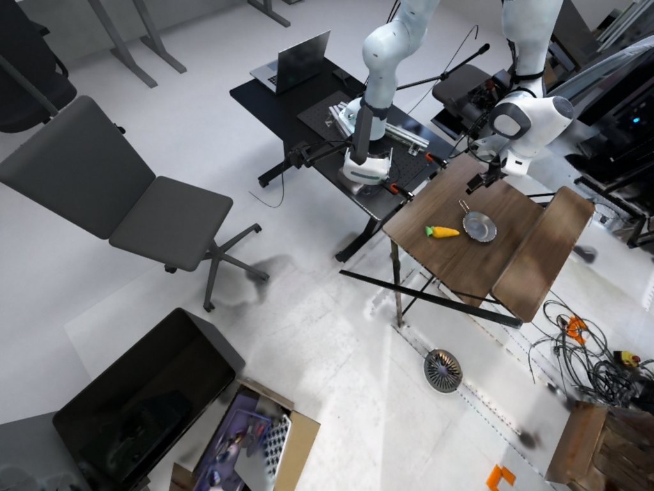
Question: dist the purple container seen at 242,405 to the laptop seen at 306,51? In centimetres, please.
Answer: 166.6 centimetres

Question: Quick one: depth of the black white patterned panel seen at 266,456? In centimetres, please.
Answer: 103.6 centimetres

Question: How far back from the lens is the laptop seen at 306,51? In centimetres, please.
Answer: 113.0 centimetres

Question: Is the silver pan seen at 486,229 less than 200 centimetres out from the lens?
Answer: Yes

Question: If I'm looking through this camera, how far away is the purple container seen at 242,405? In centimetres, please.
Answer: 113.5 centimetres

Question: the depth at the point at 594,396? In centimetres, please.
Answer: 143.4 centimetres

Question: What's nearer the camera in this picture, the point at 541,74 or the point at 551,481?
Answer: The point at 541,74

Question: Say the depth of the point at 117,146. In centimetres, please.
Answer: 101.3 centimetres

